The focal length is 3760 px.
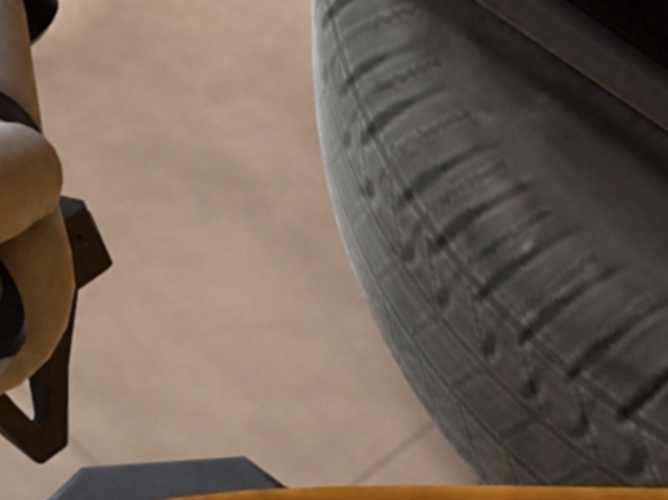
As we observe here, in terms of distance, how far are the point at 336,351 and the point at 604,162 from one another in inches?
8.95

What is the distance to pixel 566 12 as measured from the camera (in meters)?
1.40

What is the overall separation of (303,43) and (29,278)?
2.071 ft

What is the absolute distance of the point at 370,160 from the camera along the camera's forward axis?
57.25 inches

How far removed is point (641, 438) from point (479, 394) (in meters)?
0.10

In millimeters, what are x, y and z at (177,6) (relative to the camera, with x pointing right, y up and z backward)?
(-70, 109, -1689)

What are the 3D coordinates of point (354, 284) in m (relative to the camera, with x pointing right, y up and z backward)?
(0.009, -0.015, -1.603)

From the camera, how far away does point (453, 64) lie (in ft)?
4.67

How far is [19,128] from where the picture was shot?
1068 mm

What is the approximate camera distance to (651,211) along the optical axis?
1.38m

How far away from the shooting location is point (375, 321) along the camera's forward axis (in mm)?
1537

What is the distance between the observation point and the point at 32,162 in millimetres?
1050

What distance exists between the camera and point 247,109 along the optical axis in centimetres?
165.6

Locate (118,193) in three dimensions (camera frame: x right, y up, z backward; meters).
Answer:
(-0.093, 0.025, -1.630)

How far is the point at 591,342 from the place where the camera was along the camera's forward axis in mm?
1372

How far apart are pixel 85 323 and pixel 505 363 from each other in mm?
245
